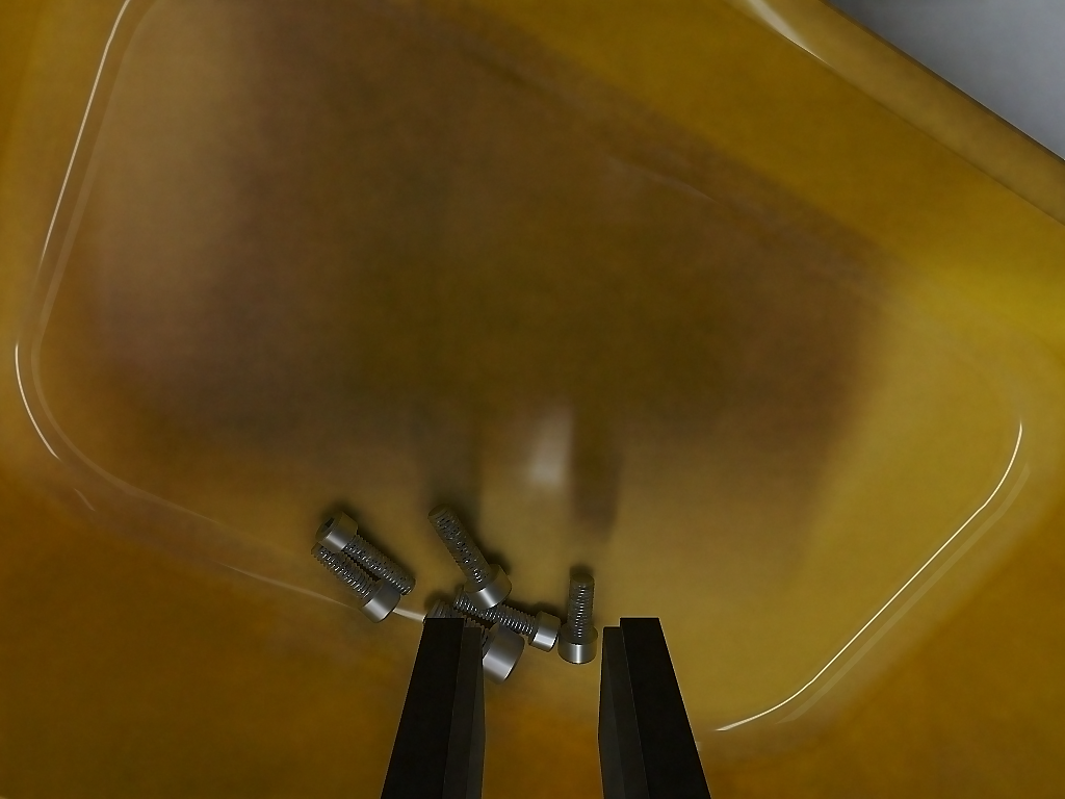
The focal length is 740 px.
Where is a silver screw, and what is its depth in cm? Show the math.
Position in the image: (569, 647)
Edge pixels: (577, 573), (577, 663)
Size in pixels = 663 − 573 = 90 px
True size ≈ 2.2 cm
Depth = focal length × true size / size in pixels = 740 × 2.2 / 90 = 18.1 cm
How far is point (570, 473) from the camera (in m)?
0.166
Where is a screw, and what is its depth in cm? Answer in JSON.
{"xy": [369, 595], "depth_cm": 17.2}
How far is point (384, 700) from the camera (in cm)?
16.9
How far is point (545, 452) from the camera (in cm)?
16.4
